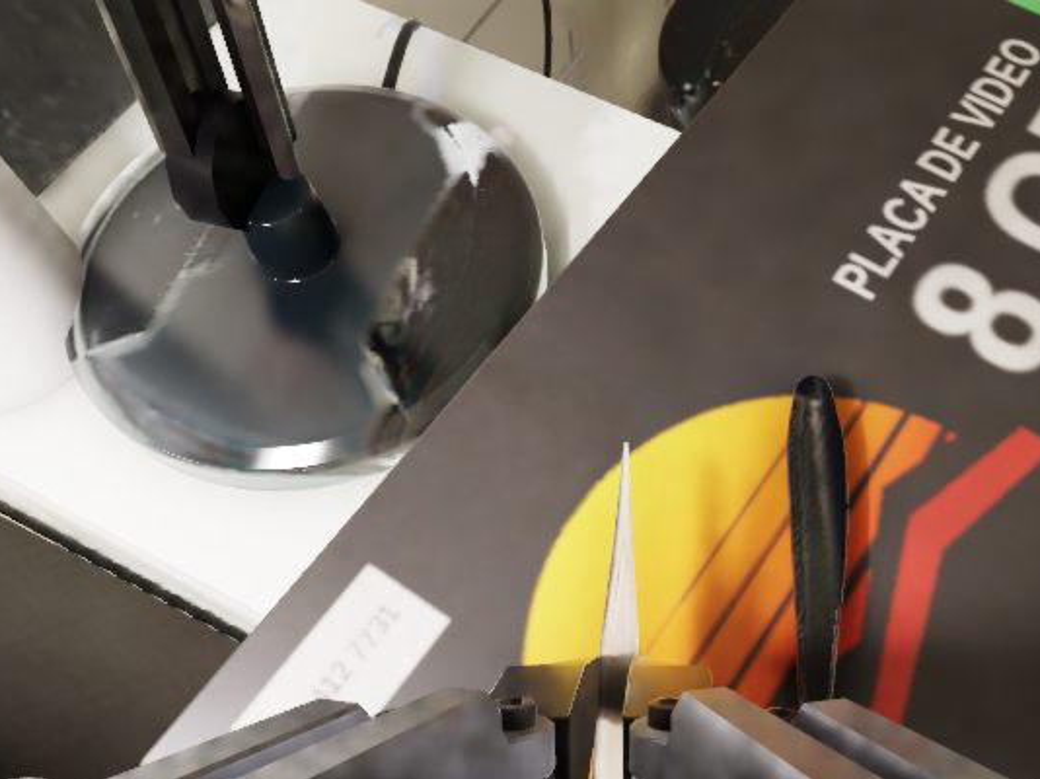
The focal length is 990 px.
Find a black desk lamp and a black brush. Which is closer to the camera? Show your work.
Black desk lamp: at (365, 275), depth ≈ 31.7 cm
Black brush: at (826, 458), depth ≈ 21.7 cm
Comparison: 21.7 < 31.7
Closer: black brush
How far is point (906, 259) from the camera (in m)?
0.246
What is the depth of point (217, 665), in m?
0.382
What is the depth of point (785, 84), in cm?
27.1
